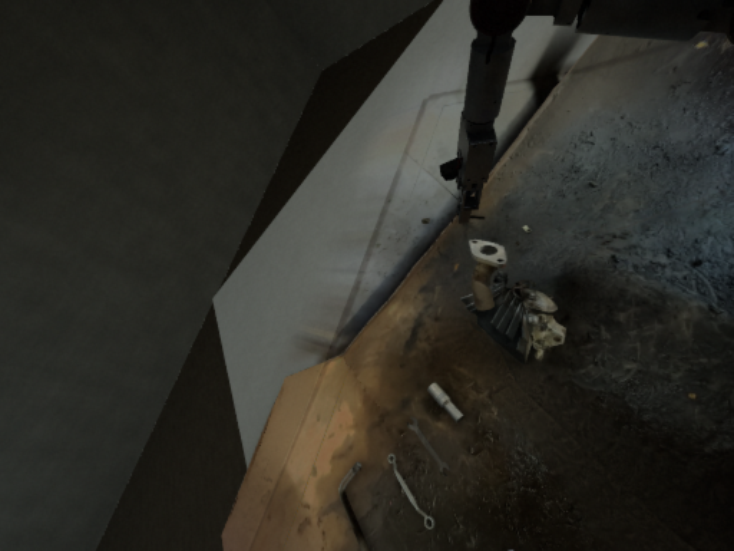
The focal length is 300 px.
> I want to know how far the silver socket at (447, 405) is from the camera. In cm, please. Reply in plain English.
53.4 centimeters, roughly.
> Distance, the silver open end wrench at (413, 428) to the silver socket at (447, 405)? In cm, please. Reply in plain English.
9.0 centimeters
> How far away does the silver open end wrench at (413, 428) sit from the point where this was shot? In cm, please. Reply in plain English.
Approximately 57.1 centimeters.
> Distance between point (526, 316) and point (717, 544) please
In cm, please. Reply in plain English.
They're about 29.6 centimeters apart.
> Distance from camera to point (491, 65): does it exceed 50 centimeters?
Nope
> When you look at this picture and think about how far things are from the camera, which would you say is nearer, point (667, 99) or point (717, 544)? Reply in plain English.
Closer: point (717, 544)
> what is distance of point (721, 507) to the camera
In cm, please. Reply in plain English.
33.2 centimeters.
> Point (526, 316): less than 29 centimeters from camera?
Nope
